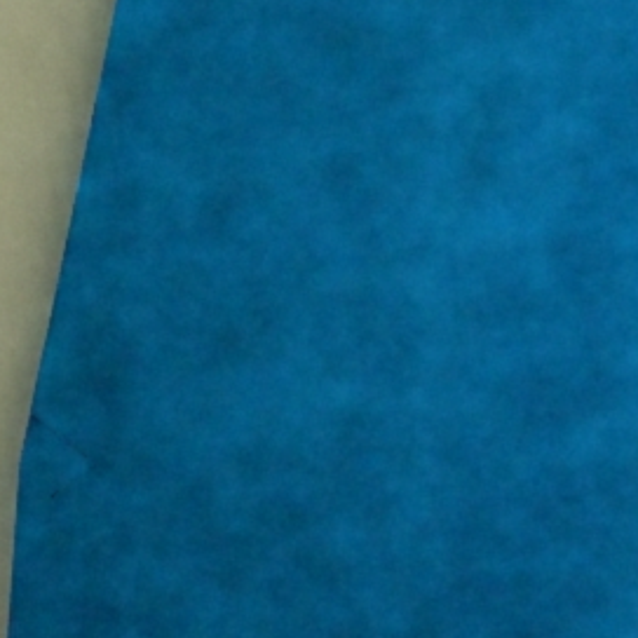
I'm checking: the spot at (66, 510) further than 7 centimetres from the camera? yes
Please tell me the depth of the spot at (535, 437) as seen from the camera. Round it. 9 centimetres
Does the spot at (575, 430) lie beyond 4 centimetres of the camera? yes
Please report the distance between the lens and the spot at (413, 528). Round it. 9 centimetres
From this vantage point, how far off is the spot at (127, 249)? Round it. 9 centimetres
Looking at this photo, what's the depth of the spot at (284, 341)? Round it. 9 centimetres
